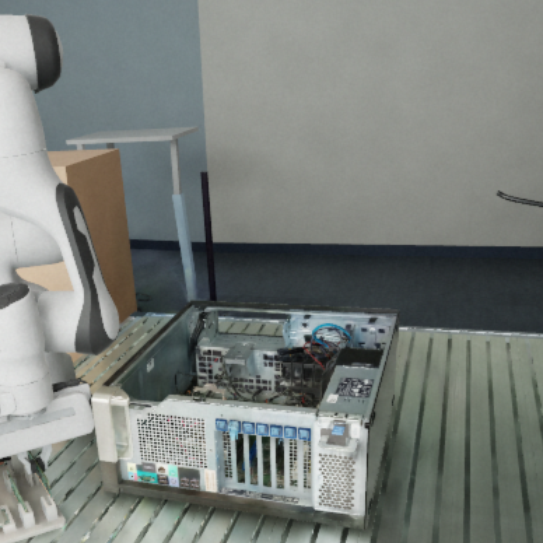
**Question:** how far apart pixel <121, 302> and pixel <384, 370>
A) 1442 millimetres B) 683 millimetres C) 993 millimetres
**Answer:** A) 1442 millimetres

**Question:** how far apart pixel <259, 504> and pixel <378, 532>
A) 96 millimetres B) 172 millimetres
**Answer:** B) 172 millimetres

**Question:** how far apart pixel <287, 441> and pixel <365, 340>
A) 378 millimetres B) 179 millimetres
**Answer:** A) 378 millimetres

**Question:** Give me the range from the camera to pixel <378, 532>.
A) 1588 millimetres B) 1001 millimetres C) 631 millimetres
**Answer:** B) 1001 millimetres

